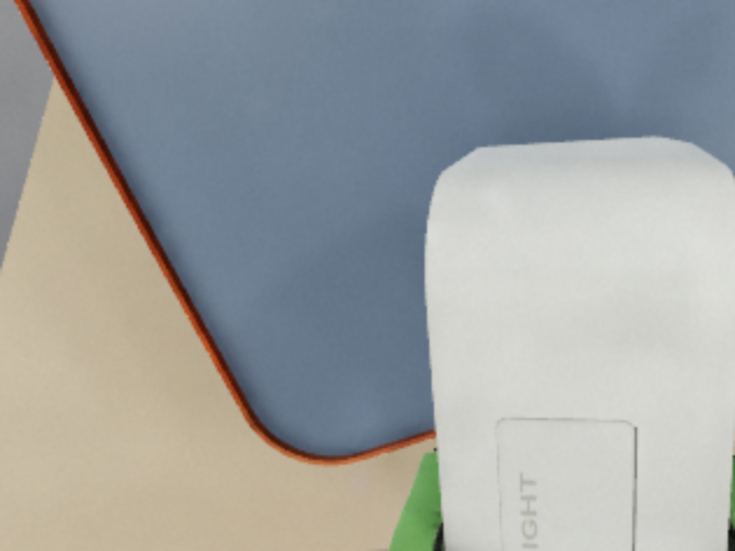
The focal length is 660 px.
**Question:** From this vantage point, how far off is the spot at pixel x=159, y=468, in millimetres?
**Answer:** 366 millimetres from the camera.

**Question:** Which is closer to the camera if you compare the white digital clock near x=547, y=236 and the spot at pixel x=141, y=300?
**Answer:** The white digital clock near x=547, y=236, it seems.

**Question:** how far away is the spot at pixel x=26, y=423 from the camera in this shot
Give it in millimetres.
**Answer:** 377 millimetres.

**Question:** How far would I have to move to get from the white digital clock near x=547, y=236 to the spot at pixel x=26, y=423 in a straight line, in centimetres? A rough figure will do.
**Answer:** roughly 35 centimetres

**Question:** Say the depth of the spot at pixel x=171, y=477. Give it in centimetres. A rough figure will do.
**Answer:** Close to 37 centimetres.

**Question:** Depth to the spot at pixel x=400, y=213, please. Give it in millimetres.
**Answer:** 195 millimetres or so.

